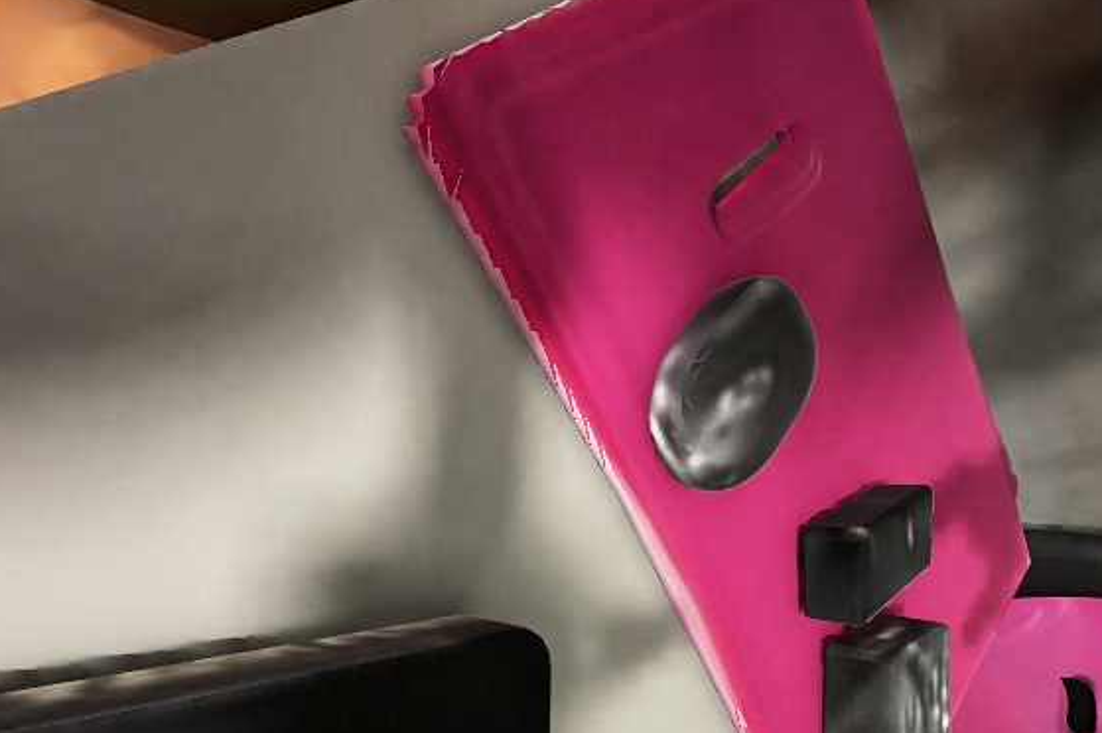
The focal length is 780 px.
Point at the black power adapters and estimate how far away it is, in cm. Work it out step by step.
Location: (888, 531)
Endpoints: (824, 657), (950, 644)
Apparent span = √((950 - 824)² + (657 - 644)²) = 127 px
Physical span ≈ 5.6 cm
Distance from the camera = focal length · physical span / apparent span = 780 · 5.6 / 127 = 34.4 cm
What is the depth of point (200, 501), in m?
0.187
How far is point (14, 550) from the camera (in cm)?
16.3
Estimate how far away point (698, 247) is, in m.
0.294
